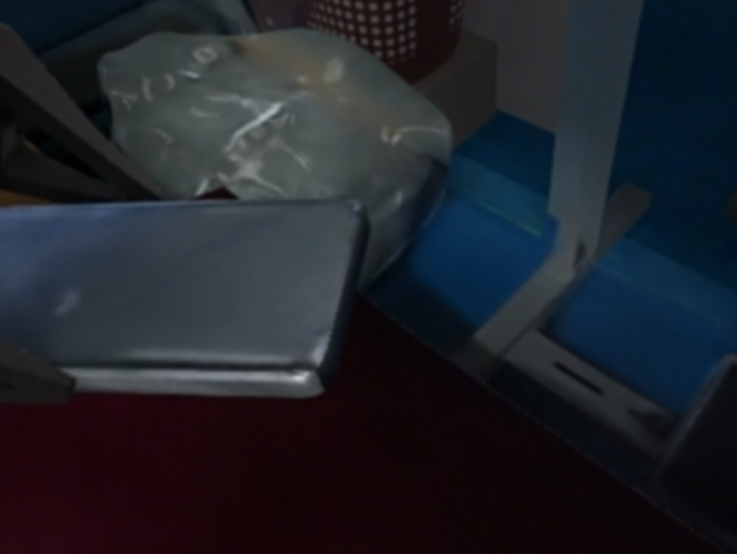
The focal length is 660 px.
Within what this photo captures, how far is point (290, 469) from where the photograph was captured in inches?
13.04

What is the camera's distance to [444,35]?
40.09 inches

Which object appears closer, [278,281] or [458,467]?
[278,281]

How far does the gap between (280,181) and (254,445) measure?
22.11 inches

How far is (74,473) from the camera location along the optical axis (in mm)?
347

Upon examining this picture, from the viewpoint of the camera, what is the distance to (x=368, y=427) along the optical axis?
1.116ft

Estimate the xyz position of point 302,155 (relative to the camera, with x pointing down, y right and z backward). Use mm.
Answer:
(-155, -80, -848)

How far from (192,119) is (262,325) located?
771 millimetres

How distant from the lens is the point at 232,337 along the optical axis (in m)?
0.20

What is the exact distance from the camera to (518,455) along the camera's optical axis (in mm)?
318

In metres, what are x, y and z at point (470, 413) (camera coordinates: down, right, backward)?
(0.070, 0.054, -0.337)

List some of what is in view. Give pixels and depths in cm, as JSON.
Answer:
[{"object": "dark phone", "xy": [250, 333], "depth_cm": 20.1}]

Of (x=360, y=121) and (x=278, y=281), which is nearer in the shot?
(x=278, y=281)

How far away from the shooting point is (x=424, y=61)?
1019mm

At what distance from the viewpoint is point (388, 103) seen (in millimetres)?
958

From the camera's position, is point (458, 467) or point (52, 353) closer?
point (52, 353)

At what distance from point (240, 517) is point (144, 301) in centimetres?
14.6

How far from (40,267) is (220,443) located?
14.4 centimetres
